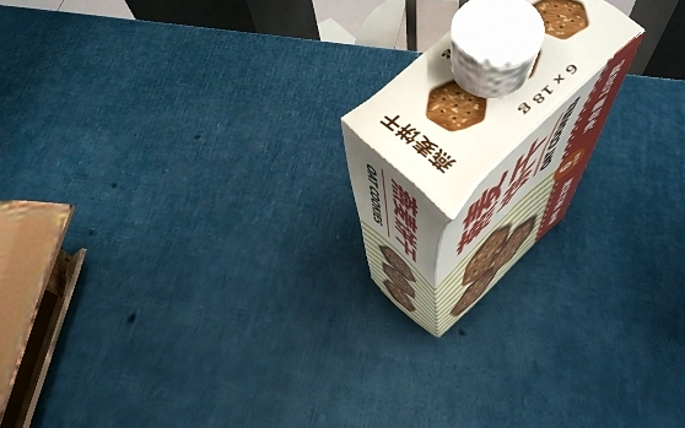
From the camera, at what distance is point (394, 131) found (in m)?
0.196

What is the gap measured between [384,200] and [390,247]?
0.042 metres

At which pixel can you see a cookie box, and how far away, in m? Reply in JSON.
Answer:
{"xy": [483, 161], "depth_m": 0.187}

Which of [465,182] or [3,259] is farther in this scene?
[3,259]

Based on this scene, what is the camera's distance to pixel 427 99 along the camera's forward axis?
199 mm

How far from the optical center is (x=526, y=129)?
190mm

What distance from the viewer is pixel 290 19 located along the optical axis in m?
0.694

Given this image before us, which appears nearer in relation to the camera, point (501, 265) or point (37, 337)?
point (501, 265)

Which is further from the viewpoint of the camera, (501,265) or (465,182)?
(501,265)

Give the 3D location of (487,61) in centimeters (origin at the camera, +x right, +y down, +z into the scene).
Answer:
(4.3, -4.5, 18.0)

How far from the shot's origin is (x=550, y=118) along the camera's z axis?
196 mm

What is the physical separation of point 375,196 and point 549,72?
74mm

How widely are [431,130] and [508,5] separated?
0.044 m

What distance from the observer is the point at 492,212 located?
0.758 feet

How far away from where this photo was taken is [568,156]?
0.259 metres

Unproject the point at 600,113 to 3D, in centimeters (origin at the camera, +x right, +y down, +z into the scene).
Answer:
(10.4, -4.0, 24.4)

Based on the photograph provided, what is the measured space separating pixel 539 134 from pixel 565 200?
12.1 centimetres

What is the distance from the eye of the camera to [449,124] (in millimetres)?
194
